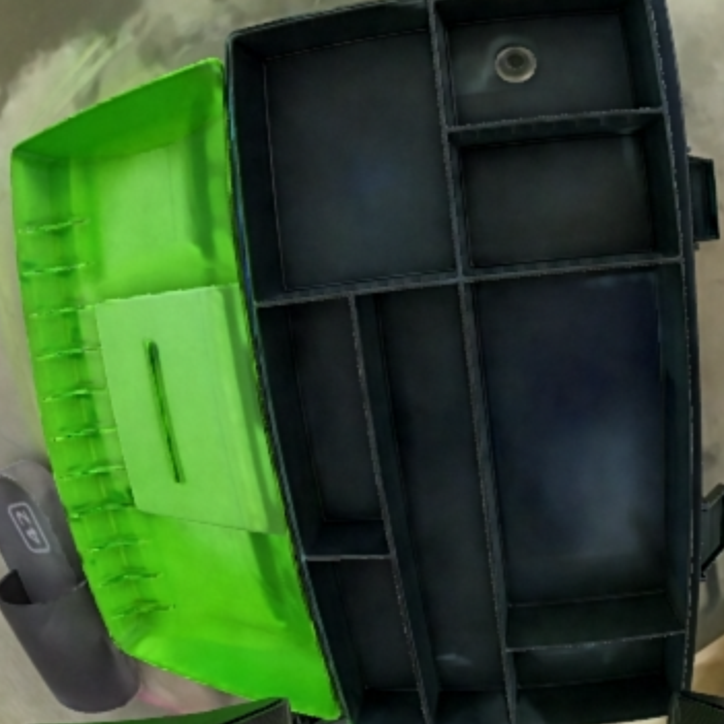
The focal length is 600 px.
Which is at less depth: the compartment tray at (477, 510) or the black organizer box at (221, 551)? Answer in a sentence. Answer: In this photo, of the compartment tray at (477, 510) and the black organizer box at (221, 551), the one closer to the camera is the compartment tray.
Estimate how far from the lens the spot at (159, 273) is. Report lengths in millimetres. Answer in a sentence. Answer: From the lens, the spot at (159, 273) is about 367 millimeters away.
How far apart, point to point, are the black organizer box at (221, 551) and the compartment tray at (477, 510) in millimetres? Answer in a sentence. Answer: A straight line from the black organizer box at (221, 551) to the compartment tray at (477, 510) would be 200 millimeters long.
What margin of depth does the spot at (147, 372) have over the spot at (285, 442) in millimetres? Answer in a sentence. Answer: Seen from the camera, the spot at (147, 372) lies further off than the spot at (285, 442) by about 83 millimeters.
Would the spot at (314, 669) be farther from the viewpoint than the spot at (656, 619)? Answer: Yes.
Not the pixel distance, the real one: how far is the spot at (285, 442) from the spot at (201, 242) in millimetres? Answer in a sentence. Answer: Between the spot at (285, 442) and the spot at (201, 242), the distance is 140 millimeters.
